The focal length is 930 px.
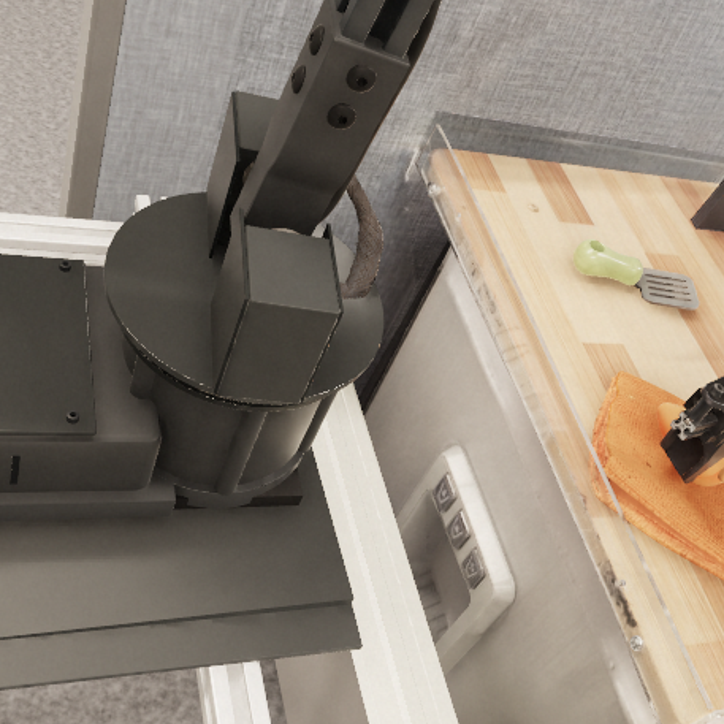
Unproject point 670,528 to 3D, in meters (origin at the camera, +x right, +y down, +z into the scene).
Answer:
(0.156, 0.084, 0.469)

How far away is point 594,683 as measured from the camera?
0.488 metres

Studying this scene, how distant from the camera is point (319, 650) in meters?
0.363

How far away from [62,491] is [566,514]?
11.05 inches

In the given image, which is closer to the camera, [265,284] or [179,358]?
[265,284]

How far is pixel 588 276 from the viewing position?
1.964 ft

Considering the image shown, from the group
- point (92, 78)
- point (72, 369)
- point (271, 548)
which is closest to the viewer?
point (72, 369)

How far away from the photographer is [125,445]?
33.5 centimetres

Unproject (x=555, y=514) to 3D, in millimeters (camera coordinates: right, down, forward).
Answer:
(109, 86, 524)

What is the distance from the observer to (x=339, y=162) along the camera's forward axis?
29.6 cm

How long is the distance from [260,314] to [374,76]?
77mm

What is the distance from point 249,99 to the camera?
1.136 feet

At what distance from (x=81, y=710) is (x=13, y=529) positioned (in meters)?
0.634

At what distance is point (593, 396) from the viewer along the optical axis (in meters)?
0.523

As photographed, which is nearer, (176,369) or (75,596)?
(176,369)

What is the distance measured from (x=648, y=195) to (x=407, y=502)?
0.289 m

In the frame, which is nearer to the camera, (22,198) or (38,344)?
(38,344)

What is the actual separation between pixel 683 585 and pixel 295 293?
0.907 ft

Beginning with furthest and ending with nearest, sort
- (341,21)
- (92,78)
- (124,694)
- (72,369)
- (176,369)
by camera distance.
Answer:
(124,694), (92,78), (72,369), (176,369), (341,21)

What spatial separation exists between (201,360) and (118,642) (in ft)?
0.360

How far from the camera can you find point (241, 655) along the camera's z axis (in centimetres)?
35.1

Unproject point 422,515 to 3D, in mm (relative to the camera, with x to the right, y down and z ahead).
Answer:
(43, 111, 671)

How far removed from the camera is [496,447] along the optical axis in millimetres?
583
